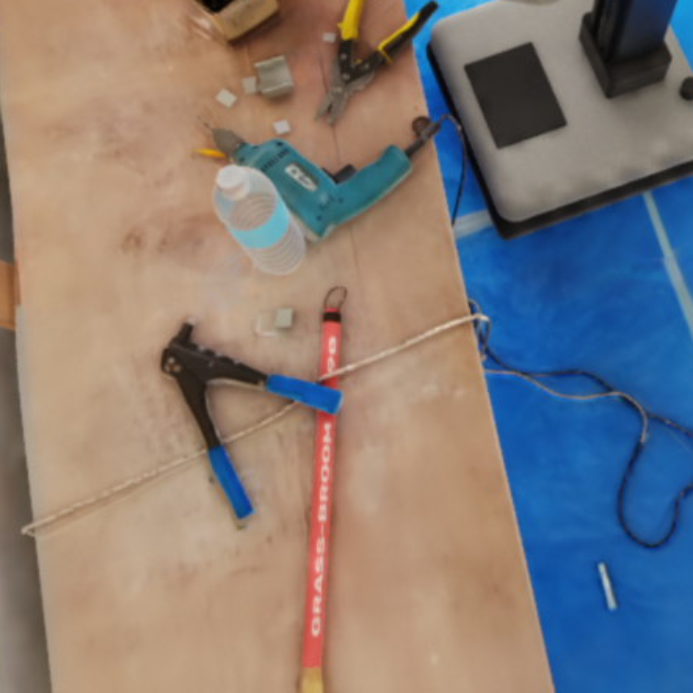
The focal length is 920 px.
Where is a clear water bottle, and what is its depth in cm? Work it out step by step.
Position in the image: (262, 206)
Edges: (236, 239), (285, 205)
Apparent span = √((285 - 236)² + (239 - 205)²) = 60 px
Physical span ≈ 7.1 cm
Distance = focal length · physical span / apparent span = 920 · 7.1 / 60 = 108.9 cm
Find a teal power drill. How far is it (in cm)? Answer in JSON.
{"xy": [306, 198], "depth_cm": 121.7}
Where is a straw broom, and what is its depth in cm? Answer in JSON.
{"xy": [315, 571], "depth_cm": 113.2}
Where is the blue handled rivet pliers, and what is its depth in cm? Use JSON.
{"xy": [179, 367], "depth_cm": 121.3}
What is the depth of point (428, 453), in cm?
118.2
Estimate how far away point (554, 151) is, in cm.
182.8
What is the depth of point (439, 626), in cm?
112.9
